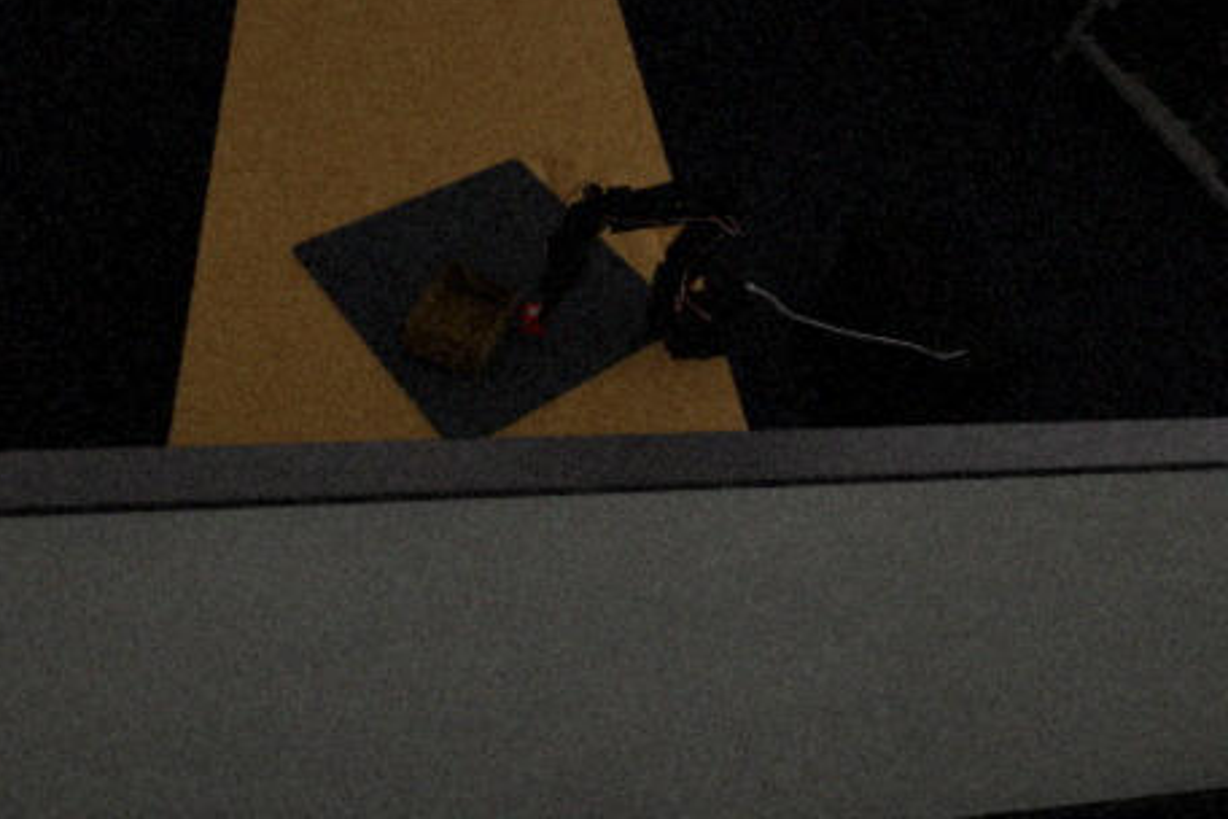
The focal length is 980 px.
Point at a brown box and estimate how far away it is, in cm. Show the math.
Position in the image: (461, 300)
Opposite edges: (420, 300), (500, 337)
Apparent span = sqrt((500 - 420)**2 + (337 - 300)**2) = 88 px
Actual span ~ 11.3 cm
Distance from the camera = focal length * actual span / apparent span = 980 * 11.3 / 88 = 125.8 cm
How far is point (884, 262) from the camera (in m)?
2.02
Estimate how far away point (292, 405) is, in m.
1.17
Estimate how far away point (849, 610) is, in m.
0.86
